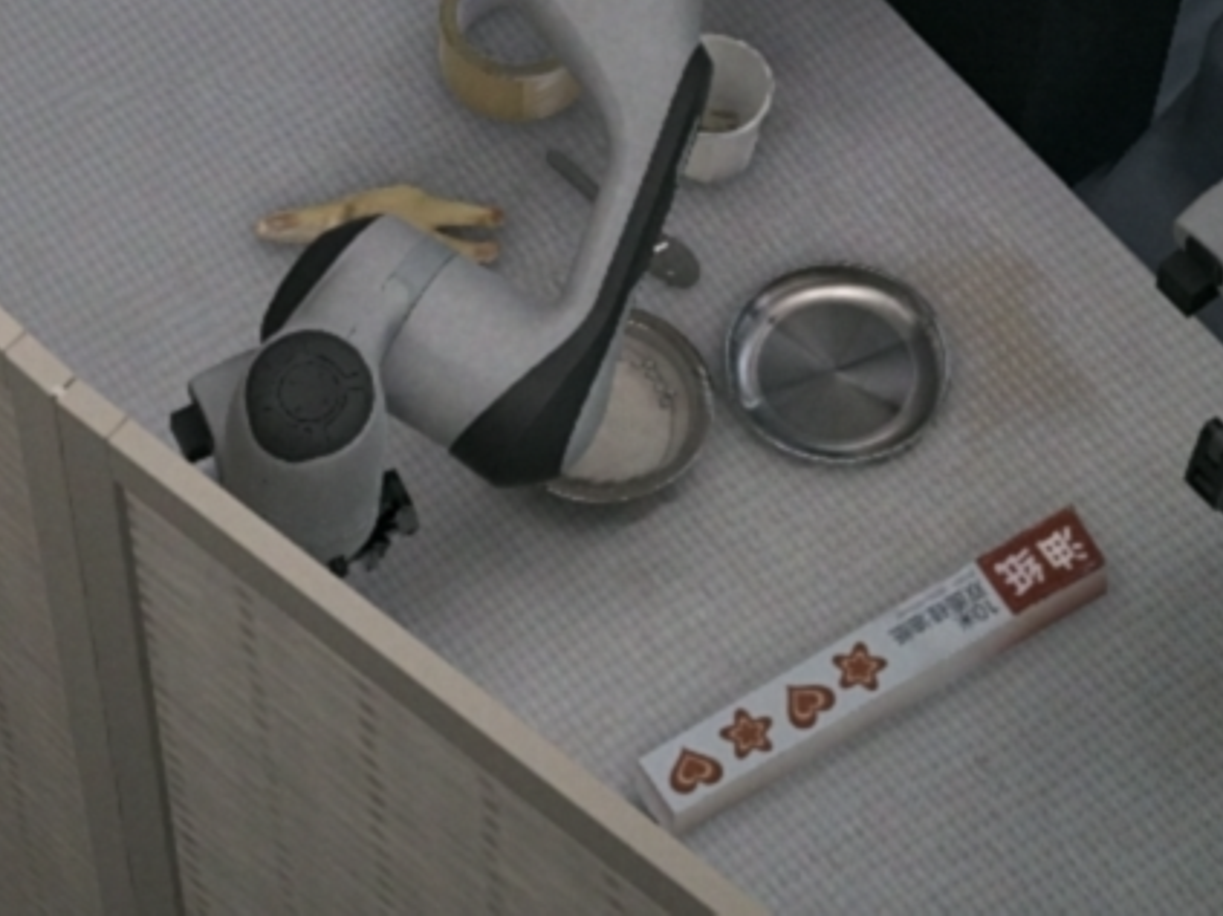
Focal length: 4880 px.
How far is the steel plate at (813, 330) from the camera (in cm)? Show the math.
Actual span ≈ 14.0 cm
Edge pixels: (722, 361), (951, 361)
Span in the image = 951 - 722 = 229 px
Distance = focal length * actual span / span in the image = 4880 * 14.0 / 229 = 298.3 cm
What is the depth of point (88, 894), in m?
2.463
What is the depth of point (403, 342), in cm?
262.0
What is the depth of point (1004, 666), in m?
2.916
